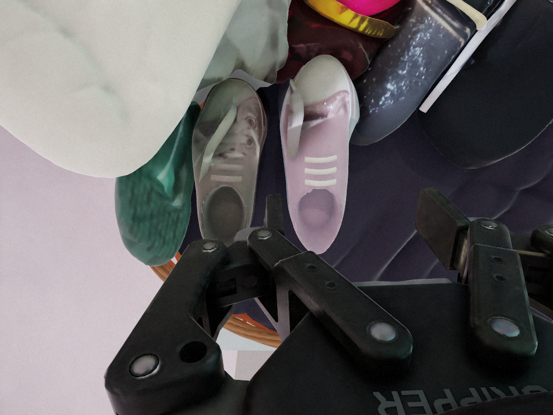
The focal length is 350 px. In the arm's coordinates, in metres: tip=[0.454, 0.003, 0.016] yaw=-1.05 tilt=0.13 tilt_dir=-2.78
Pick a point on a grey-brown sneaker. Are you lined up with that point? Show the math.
Grey-brown sneaker: pixel (238, 140)
Where the gripper would land: (328, 145)
Gap right in the picture ≈ -0.063 m
Gap up in the picture ≈ -0.001 m
Picture right, in the arm's axes = (cos(yaw), sin(yaw)) = (cos(-1.05), sin(-1.05)) = (0.498, -0.867)
Picture up, in the arm's axes = (-sin(yaw), cos(yaw)) = (0.867, 0.498)
Move = gap right × picture right + gap up × picture up = -0.063 × (0.498, -0.867) + (-0.001) × (0.867, 0.498) = (-0.032, 0.054) m
Goal = tip + move = (0.454, 0.003) + (-0.032, 0.054) = (0.422, 0.057) m
Length of the move = √((-0.032)² + 0.054²) = 0.063 m
Lined up (within 0.02 m)? 0.063 ≥ 0.02, so no
